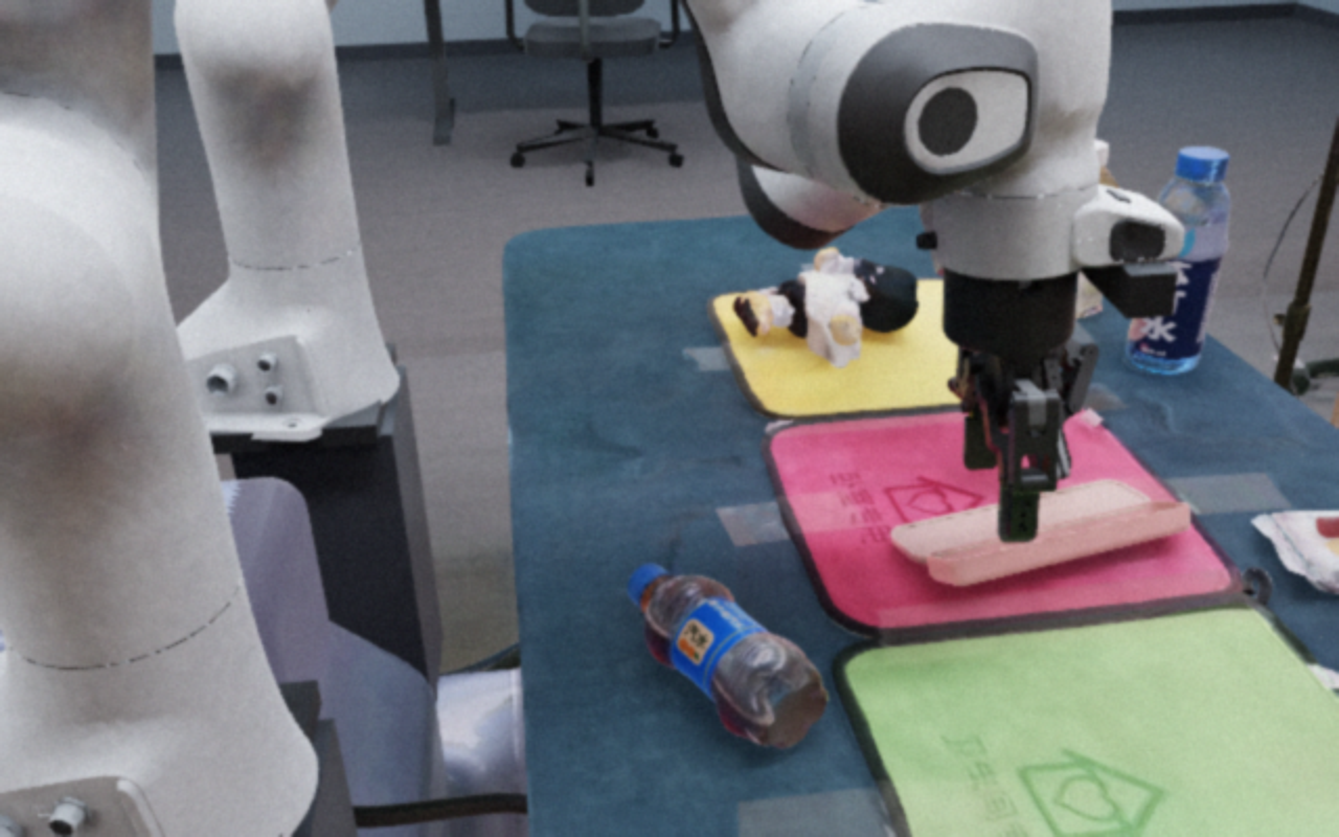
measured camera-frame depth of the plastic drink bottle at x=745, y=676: 67.4 centimeters
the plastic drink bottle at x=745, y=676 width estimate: 5.2 centimeters
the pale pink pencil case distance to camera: 87.9 centimeters
